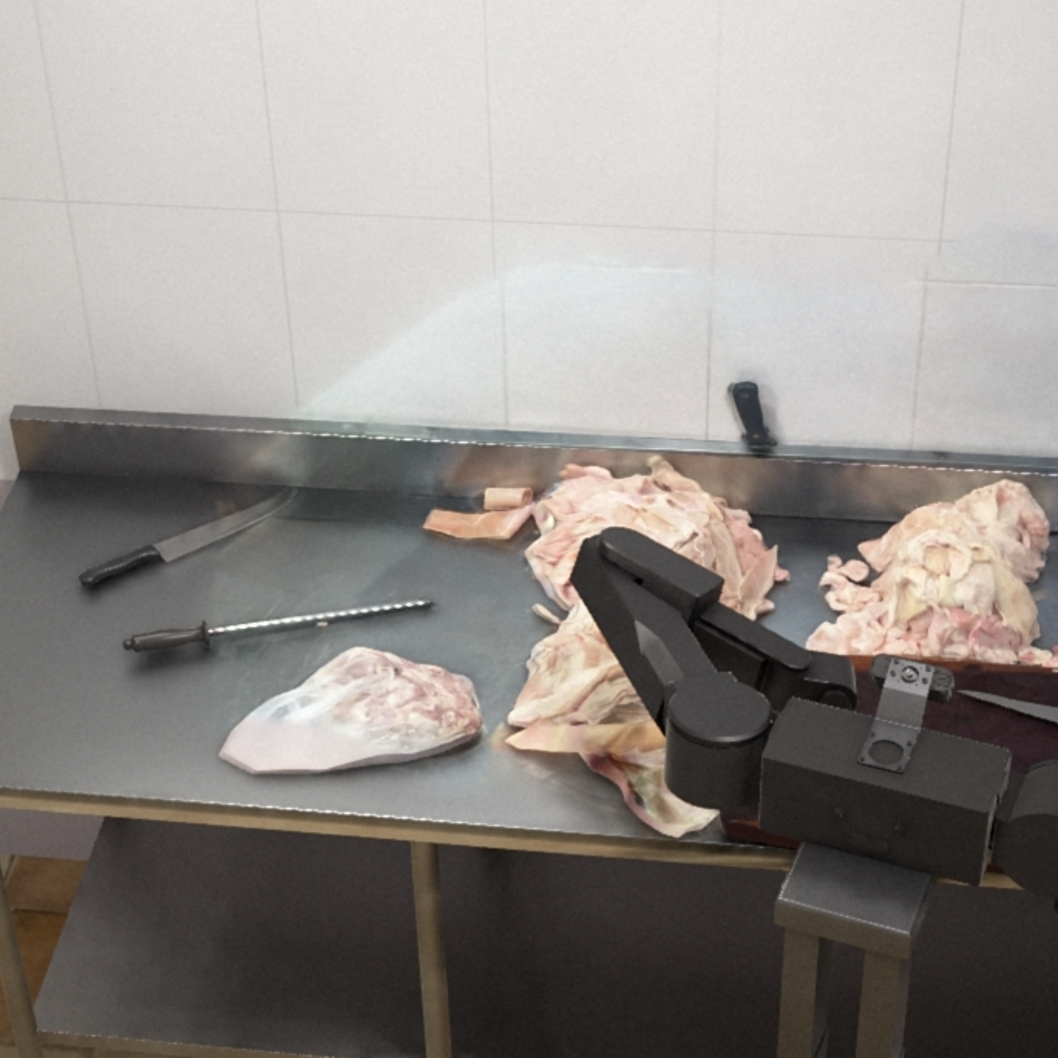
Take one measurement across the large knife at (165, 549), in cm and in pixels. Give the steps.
Real size ≈ 33.5 cm
Edges: (78, 581), (279, 508)
Size in pixels = √((279 - 78)² + (581 - 508)²) = 214 px
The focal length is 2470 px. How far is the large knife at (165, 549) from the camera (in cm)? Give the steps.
Depth = focal length × real size / size in pixels = 2470 × 33.5 / 214 = 386.7 cm
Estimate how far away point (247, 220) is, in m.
3.574
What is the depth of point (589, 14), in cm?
328.7
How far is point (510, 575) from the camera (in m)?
3.642
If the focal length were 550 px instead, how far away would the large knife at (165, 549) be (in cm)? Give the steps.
Depth = focal length × real size / size in pixels = 550 × 33.5 / 214 = 86.1 cm
